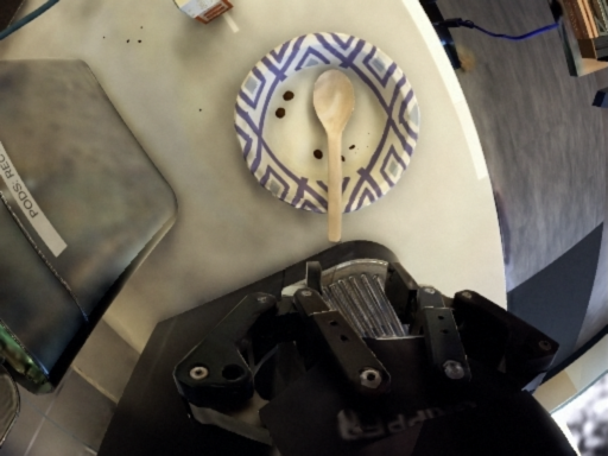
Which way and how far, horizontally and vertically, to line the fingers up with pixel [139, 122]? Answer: 0.195 m to the left, 0.115 m up
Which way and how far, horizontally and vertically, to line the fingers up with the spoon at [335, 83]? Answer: 0.001 m to the left, 0.137 m up
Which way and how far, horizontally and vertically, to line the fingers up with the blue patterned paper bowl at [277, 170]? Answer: 0.051 m to the left, 0.059 m up
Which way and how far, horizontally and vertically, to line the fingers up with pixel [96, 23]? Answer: 0.249 m to the left, 0.238 m up
